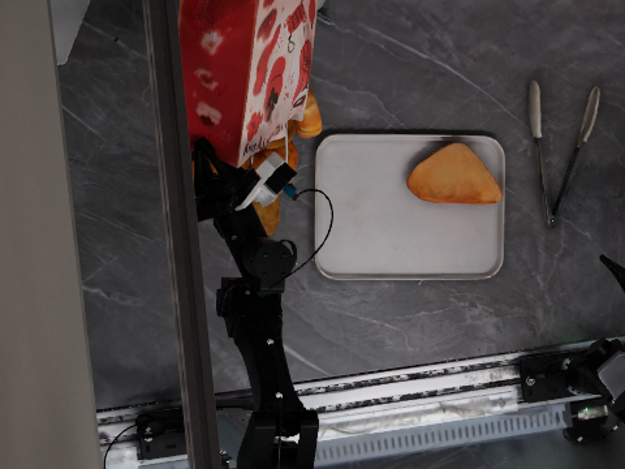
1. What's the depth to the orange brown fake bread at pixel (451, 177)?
Looks like 4.30 metres.
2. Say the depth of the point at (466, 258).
It's 4.34 metres away.
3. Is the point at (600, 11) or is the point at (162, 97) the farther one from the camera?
The more distant is the point at (600, 11).
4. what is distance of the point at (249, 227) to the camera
Somewhere near 3.92 metres.
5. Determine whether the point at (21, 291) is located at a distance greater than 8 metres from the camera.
no
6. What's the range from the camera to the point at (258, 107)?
Somewhere near 3.89 metres.
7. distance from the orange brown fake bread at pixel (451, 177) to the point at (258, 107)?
That's roughly 0.51 metres.
